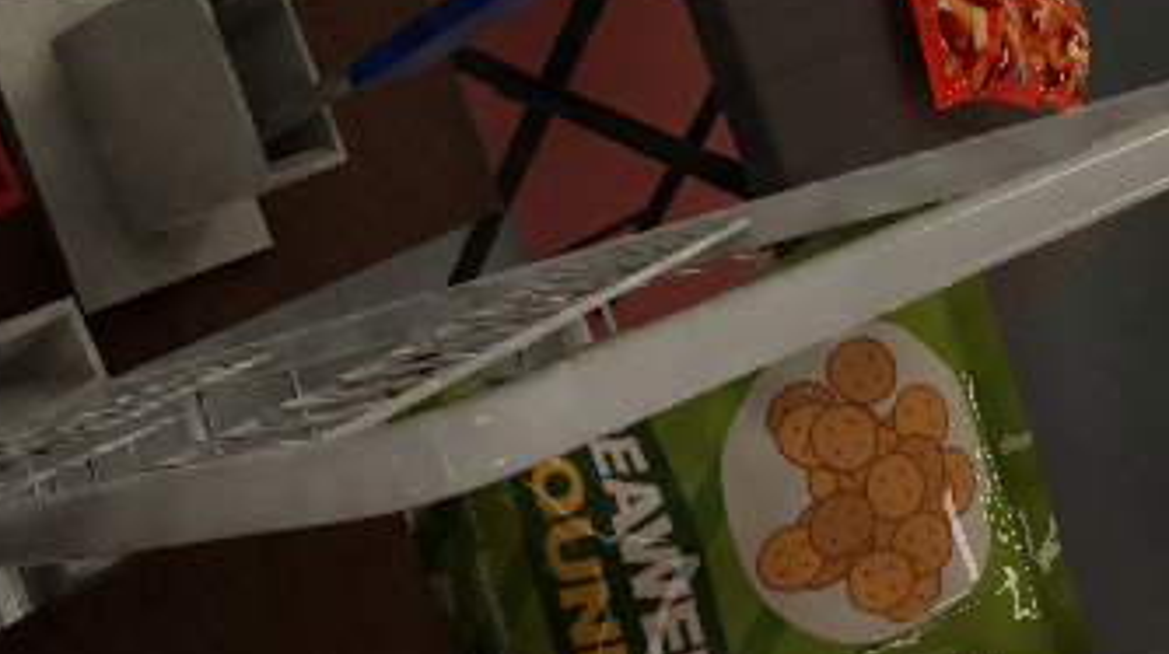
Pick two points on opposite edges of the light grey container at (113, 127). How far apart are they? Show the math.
Real span ≈ 8.5 cm
Edge pixels: (15, 160), (307, 53)
Span in the image = √((307 - 15)² + (160 - 53)²) = 311 px
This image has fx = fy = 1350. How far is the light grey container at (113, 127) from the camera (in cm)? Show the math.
Distance from the camera = focal length · real span / span in the image = 1350 · 8.5 / 311 = 36.9 cm
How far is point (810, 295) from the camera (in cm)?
28.6
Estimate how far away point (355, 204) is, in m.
0.454
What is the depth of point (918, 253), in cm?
29.6
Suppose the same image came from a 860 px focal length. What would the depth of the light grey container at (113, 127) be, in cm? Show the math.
Distance from the camera = focal length · real span / span in the image = 860 · 8.5 / 311 = 23.5 cm
